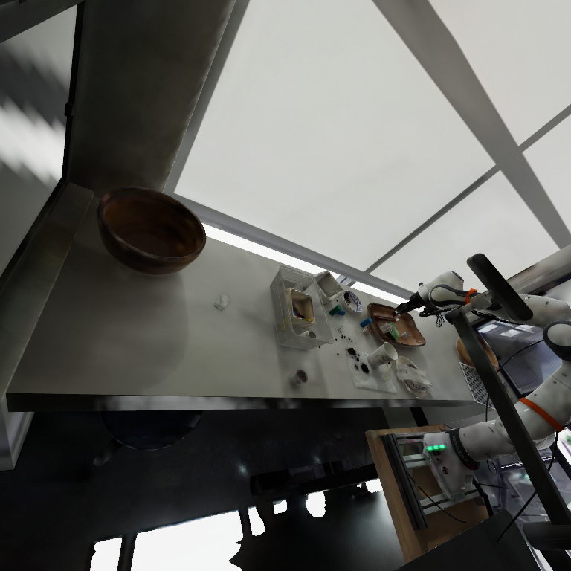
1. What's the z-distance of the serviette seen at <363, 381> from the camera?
around 1.150 m
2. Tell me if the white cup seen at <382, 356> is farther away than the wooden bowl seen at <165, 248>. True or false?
true
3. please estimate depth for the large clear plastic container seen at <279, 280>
around 1.075 m
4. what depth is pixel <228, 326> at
around 0.909 m
